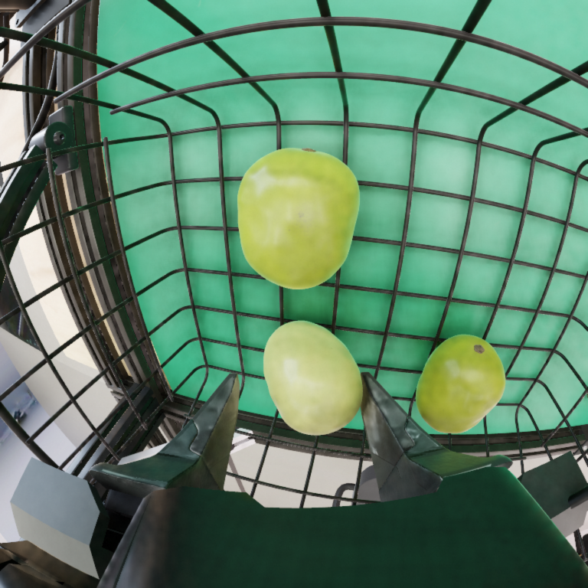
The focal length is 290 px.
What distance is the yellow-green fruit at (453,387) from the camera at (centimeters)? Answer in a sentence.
Measured from the camera, the yellow-green fruit at (453,387) is 10.7 cm away.
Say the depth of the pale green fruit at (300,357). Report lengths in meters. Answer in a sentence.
In this image, the depth of the pale green fruit at (300,357) is roughly 0.115 m.
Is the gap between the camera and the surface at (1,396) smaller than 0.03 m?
nope
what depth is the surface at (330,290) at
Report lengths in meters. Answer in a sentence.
The range from the camera to the surface at (330,290) is 0.143 m.
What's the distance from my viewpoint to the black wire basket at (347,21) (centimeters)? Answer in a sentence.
Measured from the camera, the black wire basket at (347,21) is 3.6 cm away.
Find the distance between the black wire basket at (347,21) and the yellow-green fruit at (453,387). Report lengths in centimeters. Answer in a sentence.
The Euclidean distance from the black wire basket at (347,21) to the yellow-green fruit at (453,387) measures 13.1 cm.
